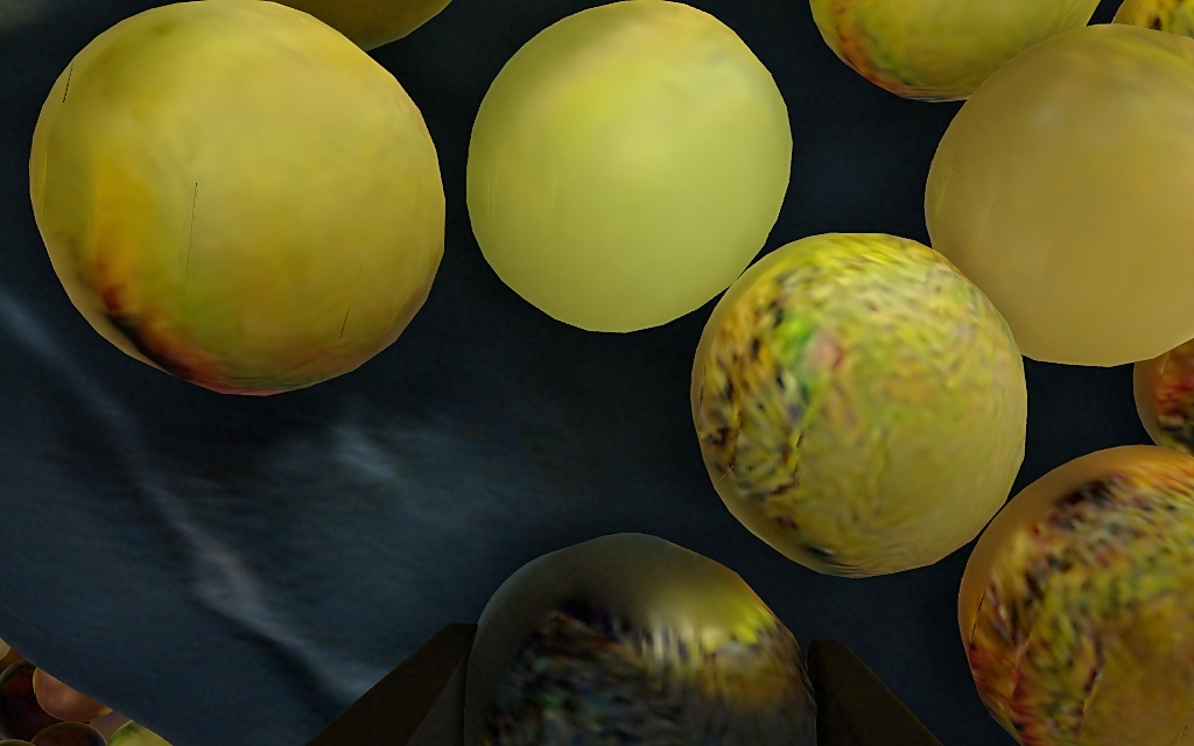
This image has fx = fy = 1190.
**Confirm or deny: the fruit at column 840, row 437 is wider than 0.59 inches. Write 1 for yes and 0 for no.**
1

**Guess how far the small green fruit at column 660, row 153 is from the lens.**
Approx. 4.0 inches.

